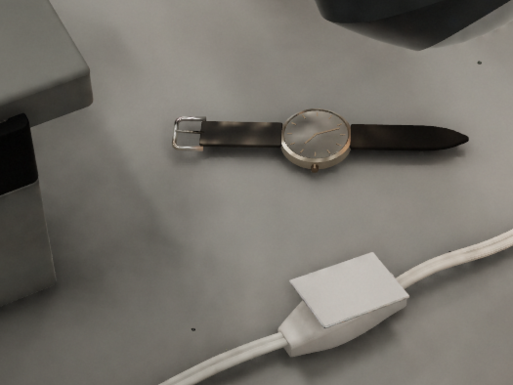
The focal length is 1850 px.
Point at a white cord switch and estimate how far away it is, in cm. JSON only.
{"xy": [339, 299], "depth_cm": 80.2}
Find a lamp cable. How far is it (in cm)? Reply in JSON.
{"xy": [421, 272], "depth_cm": 83.1}
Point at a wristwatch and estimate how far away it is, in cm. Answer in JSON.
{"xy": [321, 146], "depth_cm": 88.5}
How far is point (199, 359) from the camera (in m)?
0.808
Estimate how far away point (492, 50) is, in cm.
94.6
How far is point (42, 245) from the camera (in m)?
0.807
